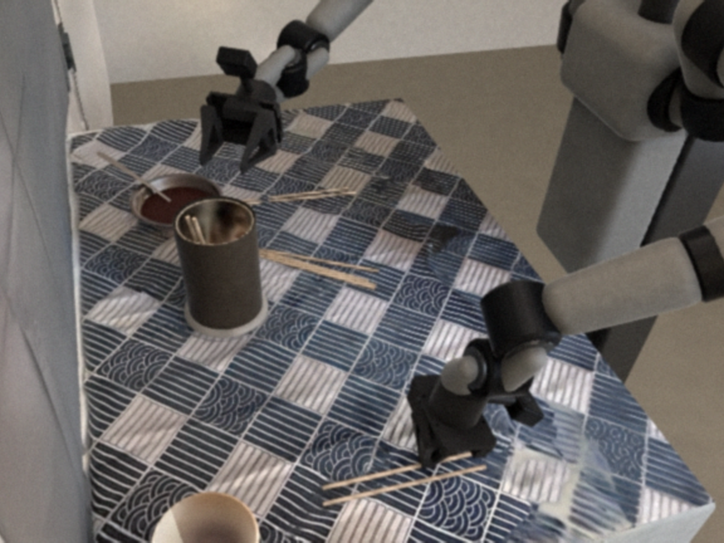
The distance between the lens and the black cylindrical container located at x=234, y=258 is 0.855 metres.
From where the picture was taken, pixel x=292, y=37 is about 0.977 metres away.
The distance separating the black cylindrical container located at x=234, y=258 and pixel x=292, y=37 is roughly 0.354 metres.
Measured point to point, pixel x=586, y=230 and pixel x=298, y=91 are 0.483 metres apart.
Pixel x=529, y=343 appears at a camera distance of 0.593 metres.
